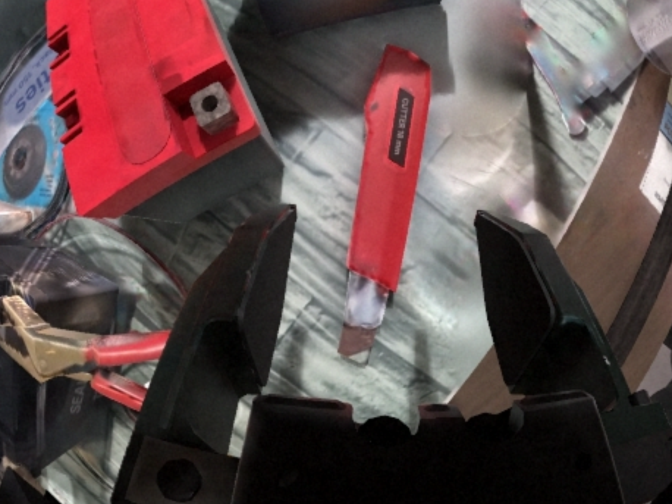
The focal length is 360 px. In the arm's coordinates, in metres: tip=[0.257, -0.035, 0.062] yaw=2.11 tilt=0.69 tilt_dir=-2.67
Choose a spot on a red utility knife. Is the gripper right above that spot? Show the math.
Red utility knife: at (386, 184)
Where the gripper would land: (375, 224)
Error right in the image ≈ 0.005 m
Error up in the image ≈ 0.019 m
Image right, in the arm's axes = (cos(yaw), sin(yaw)) = (cos(2.11), sin(2.11)) = (-0.513, 0.858)
Image up, in the arm's axes = (-sin(yaw), cos(yaw)) = (-0.858, -0.513)
Move = error right × image right + error up × image up = 0.005 × (-0.513, 0.858) + 0.019 × (-0.858, -0.513) = (-0.019, -0.005) m
New position = tip + move = (0.257, -0.035) + (-0.019, -0.005) = (0.238, -0.040) m
Length of the move = √((-0.019)² + (-0.005)²) = 0.01965 m
Lined up (within 0.02 m)? 0.01965 < 0.02, so yes
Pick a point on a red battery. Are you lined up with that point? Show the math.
Red battery: at (191, 59)
Where the gripper would land: (375, 224)
Error right in the image ≈ -0.066 m
Error up in the image ≈ 0.047 m
Image right, in the arm's axes = (cos(yaw), sin(yaw)) = (cos(2.11), sin(2.11)) = (-0.513, 0.858)
Image up, in the arm's axes = (-sin(yaw), cos(yaw)) = (-0.858, -0.513)
Move = error right × image right + error up × image up = -0.066 × (-0.513, 0.858) + 0.047 × (-0.858, -0.513) = (-0.006, -0.081) m
New position = tip + move = (0.257, -0.035) + (-0.006, -0.081) = (0.251, -0.116) m
Length of the move = √((-0.006)² + (-0.081)²) = 0.081 m
Lined up (within 0.02 m)? 0.081 ≥ 0.02, so no
